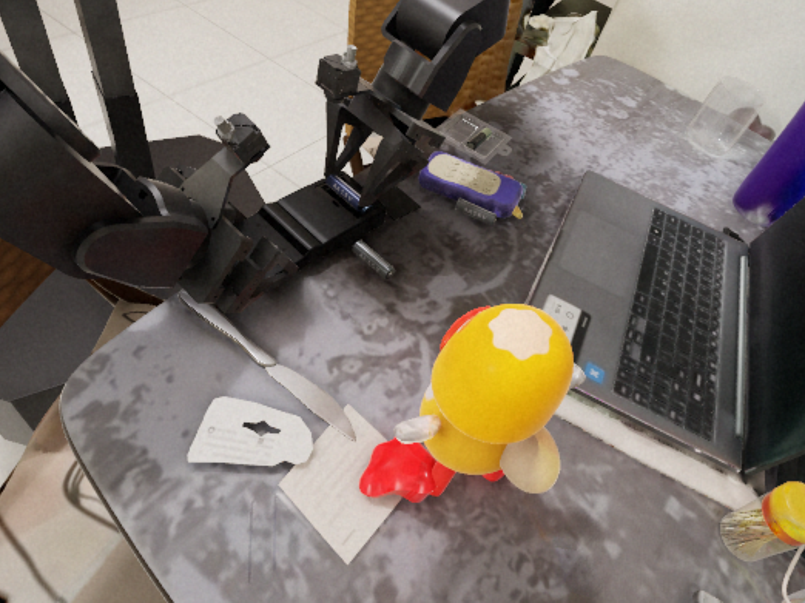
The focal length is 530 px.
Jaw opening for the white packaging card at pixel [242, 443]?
4.8 cm
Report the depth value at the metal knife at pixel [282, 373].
44.2 cm
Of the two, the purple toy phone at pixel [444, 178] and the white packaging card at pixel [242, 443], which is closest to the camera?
The white packaging card
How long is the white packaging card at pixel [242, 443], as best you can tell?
8.1 cm
